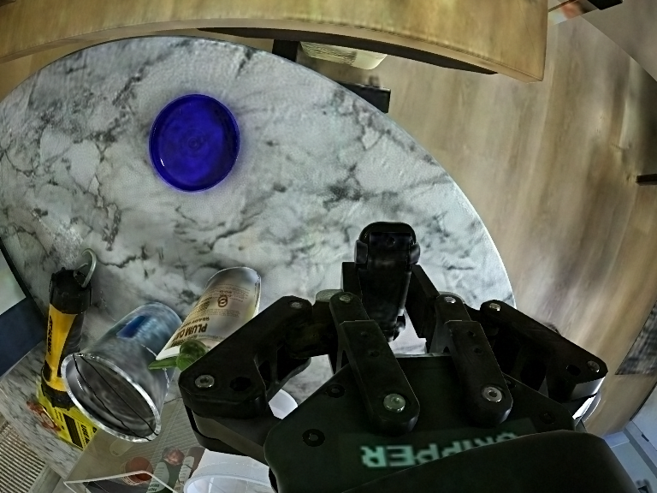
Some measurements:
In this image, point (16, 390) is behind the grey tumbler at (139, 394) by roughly 17.9 centimetres.
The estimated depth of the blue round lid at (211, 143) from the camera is 25.9 centimetres.
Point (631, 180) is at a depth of 98.8 centimetres.
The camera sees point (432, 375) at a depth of 8.4 centimetres.
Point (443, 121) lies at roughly 93.3 centimetres from the camera.
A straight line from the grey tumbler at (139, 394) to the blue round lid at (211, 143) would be 21.3 centimetres long.
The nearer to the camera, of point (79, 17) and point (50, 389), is point (79, 17).
